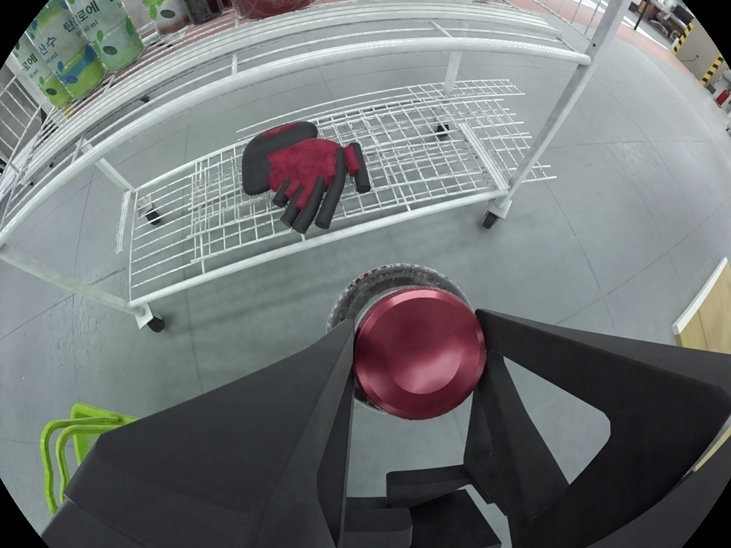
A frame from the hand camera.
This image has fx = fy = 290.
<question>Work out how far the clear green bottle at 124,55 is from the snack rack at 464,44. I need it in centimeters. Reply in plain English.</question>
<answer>distance from the clear green bottle at 124,55 to the snack rack at 464,44 is roughly 34.0 centimeters</answer>
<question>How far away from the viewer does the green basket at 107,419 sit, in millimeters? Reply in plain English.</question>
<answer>Looking through the camera, the green basket at 107,419 is about 221 millimeters away.</answer>
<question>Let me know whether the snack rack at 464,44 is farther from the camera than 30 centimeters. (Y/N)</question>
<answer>N</answer>
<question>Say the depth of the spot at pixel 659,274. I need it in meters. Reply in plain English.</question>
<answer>The camera is separated from the spot at pixel 659,274 by 0.492 meters.</answer>
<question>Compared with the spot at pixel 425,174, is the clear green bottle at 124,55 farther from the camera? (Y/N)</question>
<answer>N</answer>
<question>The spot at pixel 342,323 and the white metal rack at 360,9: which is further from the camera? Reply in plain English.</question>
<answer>Out of the spot at pixel 342,323 and the white metal rack at 360,9, the one further from the camera is the white metal rack at 360,9.</answer>
